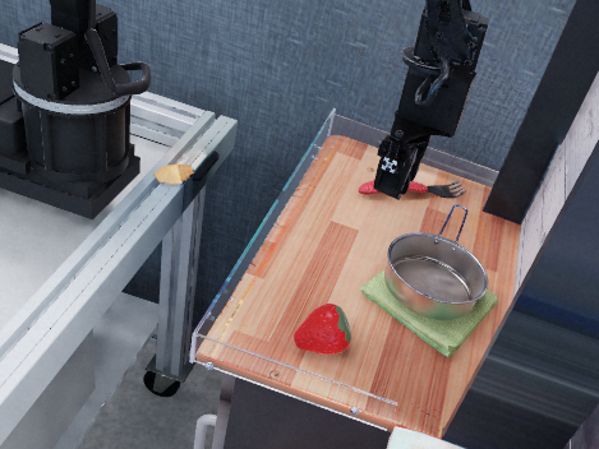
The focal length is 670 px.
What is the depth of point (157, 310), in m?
1.018
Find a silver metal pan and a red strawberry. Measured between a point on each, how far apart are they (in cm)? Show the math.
Silver metal pan: pixel (434, 264), depth ~ 65.7 cm
Red strawberry: pixel (312, 336), depth ~ 52.1 cm
Gap in the image plane ~ 12.5 cm
Depth gap = 65.7 - 52.1 = 13.6 cm
Total distance = sqrt(gap in the image plane**2 + depth gap**2) = sqrt(12.5**2 + 13.6**2) = 18.5 cm
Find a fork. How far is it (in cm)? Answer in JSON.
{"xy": [433, 189], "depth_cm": 76.7}
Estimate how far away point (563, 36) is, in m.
0.621
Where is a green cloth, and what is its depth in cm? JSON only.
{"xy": [443, 343], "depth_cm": 57.0}
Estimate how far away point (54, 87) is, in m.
0.528
